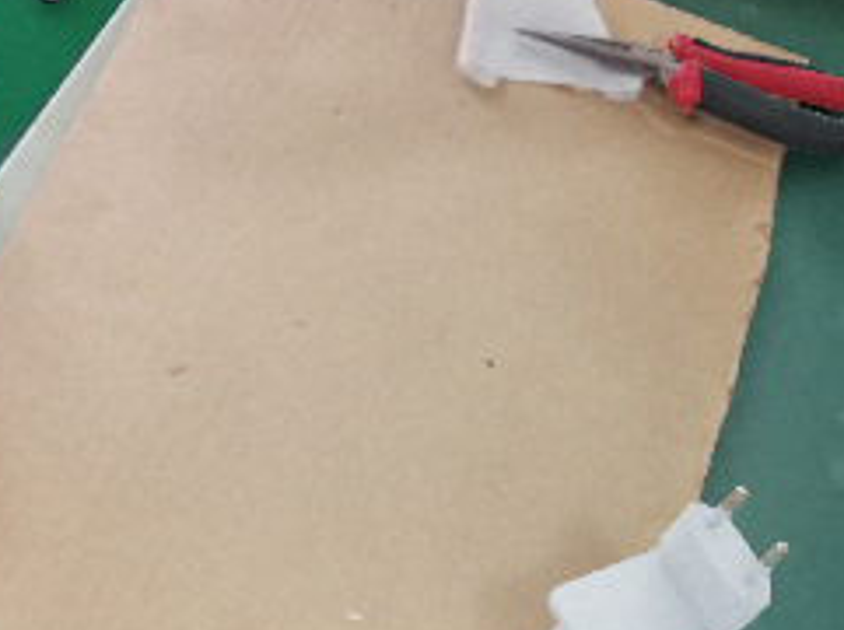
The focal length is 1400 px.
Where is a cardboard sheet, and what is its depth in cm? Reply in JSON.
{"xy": [295, 449], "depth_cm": 46.9}
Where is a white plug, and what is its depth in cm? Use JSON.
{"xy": [632, 628], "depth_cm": 38.7}
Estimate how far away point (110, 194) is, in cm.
51.1
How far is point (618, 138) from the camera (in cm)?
59.2
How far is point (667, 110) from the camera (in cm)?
60.9
